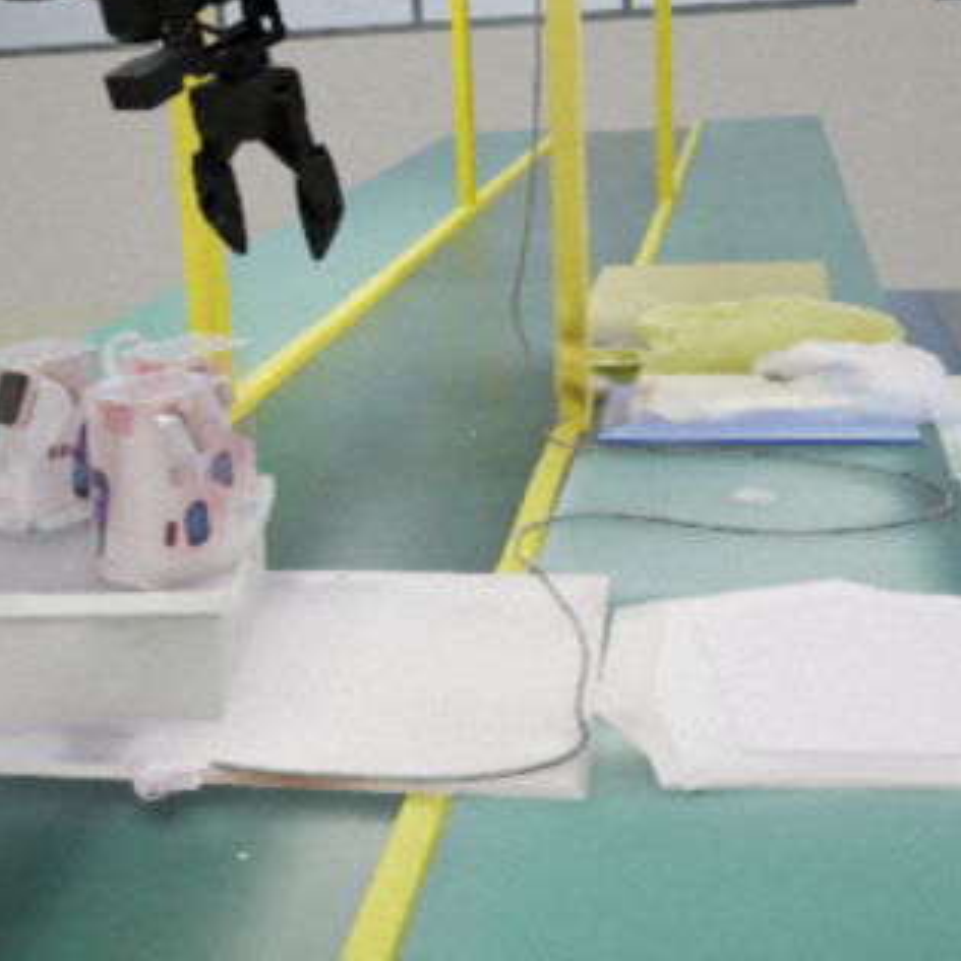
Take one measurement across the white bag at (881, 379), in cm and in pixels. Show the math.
Real size ≈ 19.0 cm
Endpoints: (768, 379), (948, 379)
Size in the image = 948 − 768 = 180 px
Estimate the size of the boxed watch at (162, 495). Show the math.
Real size ≈ 15.1 cm
Endpoints: (153, 372), (169, 588)
Size in the image = √((169 − 153)² + (588 − 372)²) = 217 px
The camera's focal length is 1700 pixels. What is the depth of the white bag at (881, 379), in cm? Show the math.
Distance = focal length × real size ÷ size in the image = 1700 × 19.0 ÷ 180 = 179.4 cm
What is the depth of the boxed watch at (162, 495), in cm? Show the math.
Distance = focal length × real size ÷ size in the image = 1700 × 15.1 ÷ 217 = 118.3 cm
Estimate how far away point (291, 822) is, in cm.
107.6
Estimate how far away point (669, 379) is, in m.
1.970
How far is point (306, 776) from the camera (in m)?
1.074
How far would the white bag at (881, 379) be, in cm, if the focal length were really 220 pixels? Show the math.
Distance = focal length × real size ÷ size in the image = 220 × 19.0 ÷ 180 = 23.2 cm
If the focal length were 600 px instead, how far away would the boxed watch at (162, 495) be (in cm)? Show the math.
Distance = focal length × real size ÷ size in the image = 600 × 15.1 ÷ 217 = 41.8 cm
